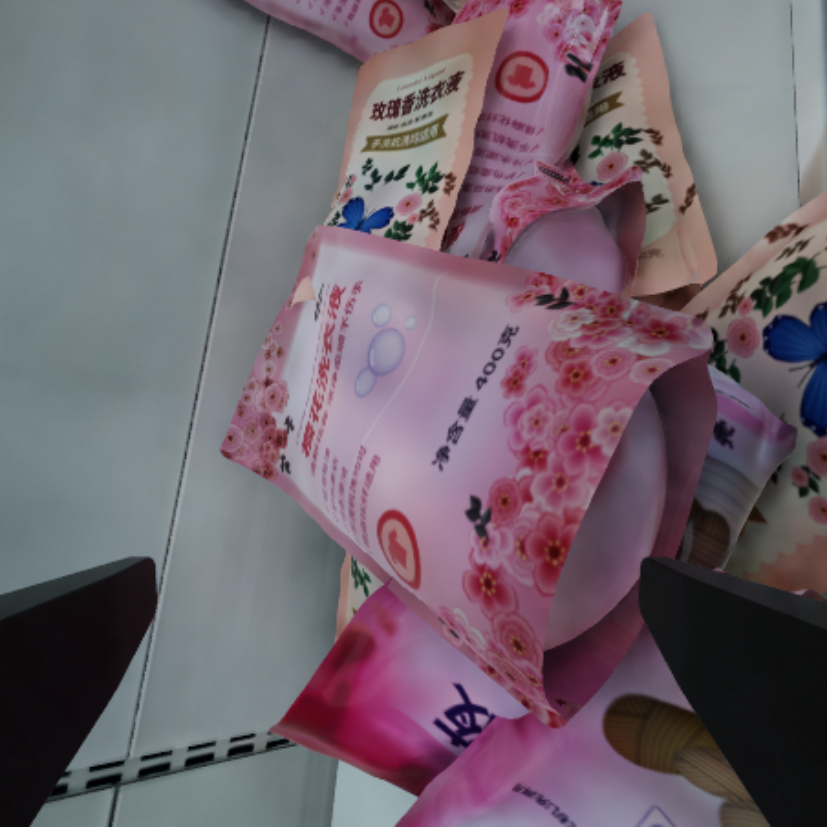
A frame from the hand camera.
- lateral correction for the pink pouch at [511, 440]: 29 millimeters to the right
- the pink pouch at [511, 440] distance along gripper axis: 39 millimeters
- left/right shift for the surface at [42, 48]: 190 millimeters to the left
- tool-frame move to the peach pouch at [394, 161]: 0 millimeters to the left / 140 millimeters up / 200 millimeters forward
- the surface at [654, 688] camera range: 147 millimeters
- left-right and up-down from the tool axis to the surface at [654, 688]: 74 millimeters to the right / 55 millimeters down
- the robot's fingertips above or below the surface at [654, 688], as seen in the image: above
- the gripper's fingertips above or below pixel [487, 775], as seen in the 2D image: above
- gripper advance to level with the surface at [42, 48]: 205 millimeters
